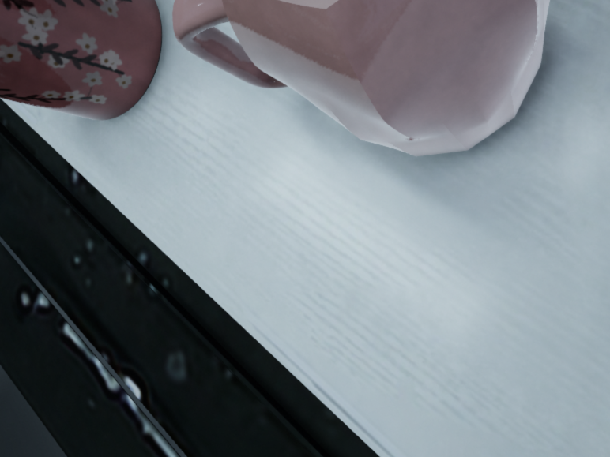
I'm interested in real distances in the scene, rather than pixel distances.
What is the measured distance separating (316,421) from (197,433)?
0.071m

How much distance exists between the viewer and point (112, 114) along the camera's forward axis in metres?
0.258

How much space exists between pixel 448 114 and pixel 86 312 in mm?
261

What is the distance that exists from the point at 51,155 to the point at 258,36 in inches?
10.69

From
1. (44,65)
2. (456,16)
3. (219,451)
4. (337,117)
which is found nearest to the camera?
(456,16)

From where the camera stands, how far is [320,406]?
8.87 inches

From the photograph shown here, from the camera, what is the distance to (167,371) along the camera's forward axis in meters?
0.261

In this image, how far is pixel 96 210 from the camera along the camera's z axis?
29.7 centimetres

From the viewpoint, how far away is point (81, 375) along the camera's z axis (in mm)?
289

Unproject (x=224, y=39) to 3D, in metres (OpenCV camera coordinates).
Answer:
(-0.029, -0.068, 0.157)

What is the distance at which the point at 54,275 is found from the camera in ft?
0.998

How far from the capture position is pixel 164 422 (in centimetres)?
26.3

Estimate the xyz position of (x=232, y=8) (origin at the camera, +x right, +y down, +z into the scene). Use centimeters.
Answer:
(-1.6, -4.8, 9.5)

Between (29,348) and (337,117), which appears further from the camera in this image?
(29,348)

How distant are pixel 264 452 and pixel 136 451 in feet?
0.285

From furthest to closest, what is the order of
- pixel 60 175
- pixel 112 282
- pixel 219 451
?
pixel 60 175, pixel 112 282, pixel 219 451

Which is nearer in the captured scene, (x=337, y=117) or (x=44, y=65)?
(x=337, y=117)

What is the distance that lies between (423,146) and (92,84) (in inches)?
6.79

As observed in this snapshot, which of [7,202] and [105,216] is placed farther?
[7,202]

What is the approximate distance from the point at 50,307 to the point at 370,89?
0.285m

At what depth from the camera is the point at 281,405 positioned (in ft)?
0.775

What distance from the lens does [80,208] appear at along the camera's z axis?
0.298 meters

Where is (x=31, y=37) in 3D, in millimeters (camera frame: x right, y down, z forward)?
(-116, -82, 194)
